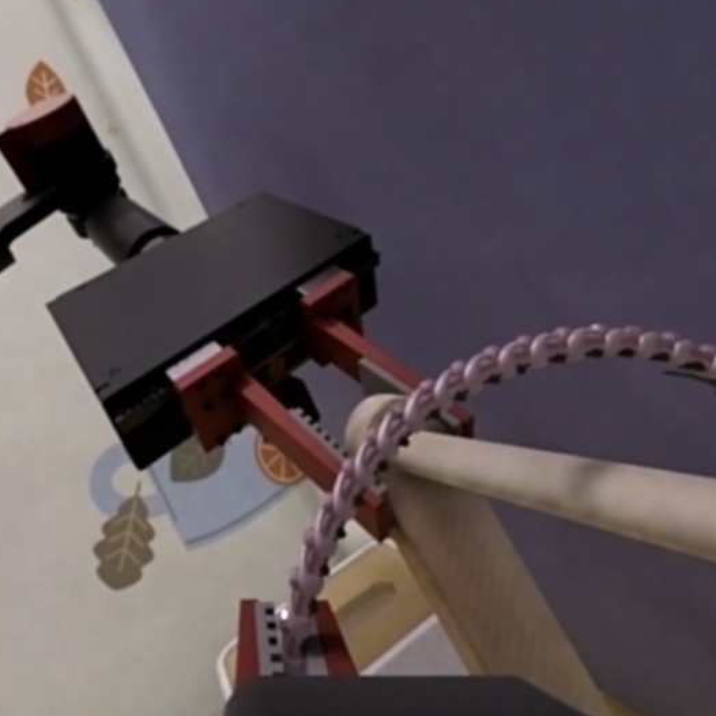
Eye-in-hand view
Q: Out of the spot at pixel column 343, row 655 and the spot at pixel column 23, row 116, which one is the farther away?
A: the spot at pixel column 23, row 116
Q: Which is the more faraway one, the spot at pixel column 124, row 252 or the pink beaded headband at column 438, row 392?
A: the spot at pixel column 124, row 252
Q: Estimate the depth separation of the spot at pixel column 233, row 677 relative to the spot at pixel column 308, row 546.
A: 12.6 in
Q: what depth is the spot at pixel column 549, row 636 at
A: 7.4 in
Q: Tell me the distance from the viewpoint to the spot at pixel column 483, row 553.
A: 6.9 in
Q: Please compute the straight-line distance between the pink beaded headband at column 438, row 392 and the spot at pixel column 549, row 636.
A: 4.6 in
